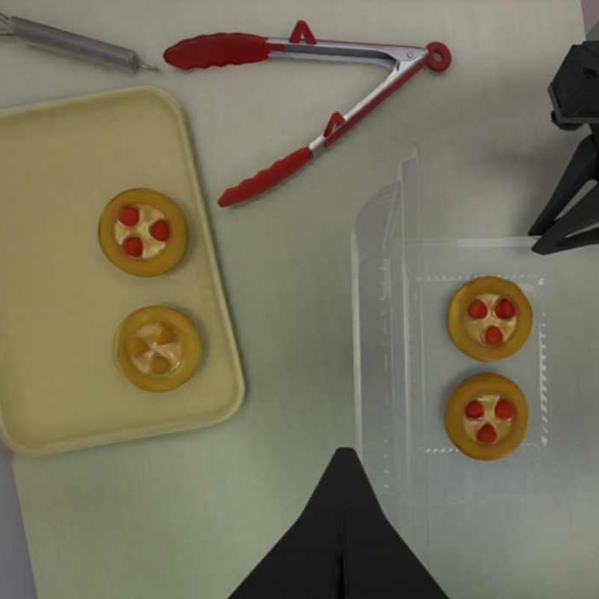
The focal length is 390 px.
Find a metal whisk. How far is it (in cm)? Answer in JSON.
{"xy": [58, 38], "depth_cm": 32.1}
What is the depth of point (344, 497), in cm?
7.5
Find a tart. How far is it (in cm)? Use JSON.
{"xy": [485, 398], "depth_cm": 32.9}
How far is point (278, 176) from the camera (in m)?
0.321
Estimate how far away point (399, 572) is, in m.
0.054
